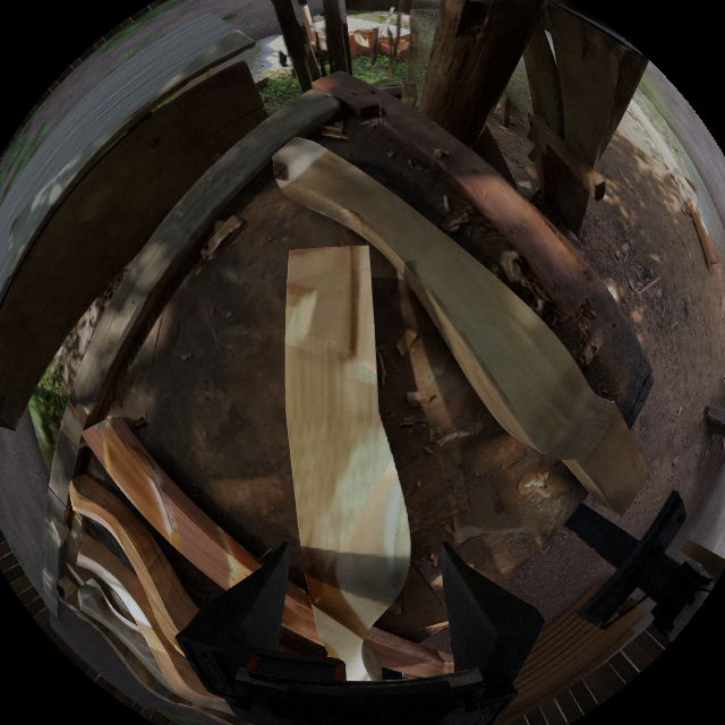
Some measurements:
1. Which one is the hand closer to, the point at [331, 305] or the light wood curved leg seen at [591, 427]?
The point at [331, 305].
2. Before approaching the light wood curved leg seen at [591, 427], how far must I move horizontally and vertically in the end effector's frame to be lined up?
16.5 cm to the right, then 6.9 cm up.
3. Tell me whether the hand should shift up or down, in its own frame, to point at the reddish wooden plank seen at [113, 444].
Up.
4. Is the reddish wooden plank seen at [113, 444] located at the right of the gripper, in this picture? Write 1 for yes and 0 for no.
0
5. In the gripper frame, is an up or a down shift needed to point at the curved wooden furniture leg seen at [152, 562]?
Down.
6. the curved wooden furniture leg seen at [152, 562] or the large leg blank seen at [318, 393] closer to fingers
The large leg blank.
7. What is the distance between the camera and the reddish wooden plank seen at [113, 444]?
19.1 cm.
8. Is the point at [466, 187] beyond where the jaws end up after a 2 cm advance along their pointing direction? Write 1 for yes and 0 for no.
1
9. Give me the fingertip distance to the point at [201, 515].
16.4 cm.
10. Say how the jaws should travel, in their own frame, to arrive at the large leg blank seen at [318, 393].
2.5 cm to the left, then 9.9 cm up, then 1.0 cm forward.
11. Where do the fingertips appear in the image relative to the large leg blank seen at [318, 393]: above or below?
Below.
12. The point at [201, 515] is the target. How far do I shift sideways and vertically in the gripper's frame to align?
14.7 cm to the left, then 2.0 cm down.
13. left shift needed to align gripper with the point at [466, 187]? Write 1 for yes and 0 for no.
0
